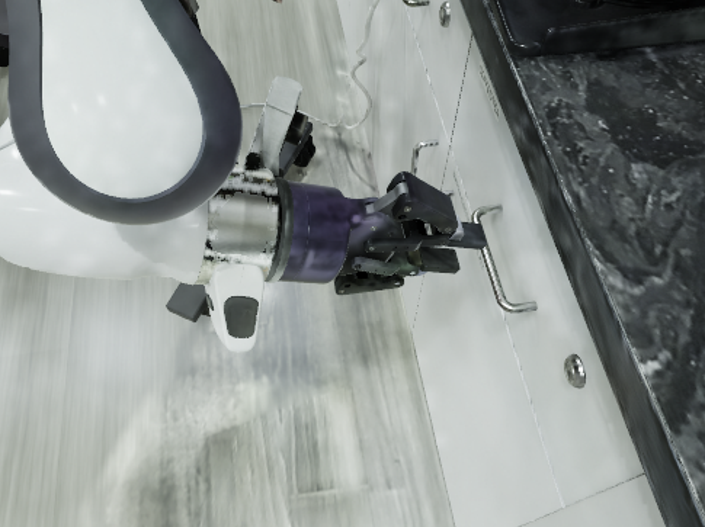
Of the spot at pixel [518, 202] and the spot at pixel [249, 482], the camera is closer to the spot at pixel [518, 202].
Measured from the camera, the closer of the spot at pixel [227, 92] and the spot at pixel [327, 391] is the spot at pixel [227, 92].
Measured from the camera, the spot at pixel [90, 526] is 41 inches away.
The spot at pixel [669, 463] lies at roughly 12 inches from the camera.
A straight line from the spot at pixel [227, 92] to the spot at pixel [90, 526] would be 41 inches long.
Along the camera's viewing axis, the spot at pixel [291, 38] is 67 inches out.
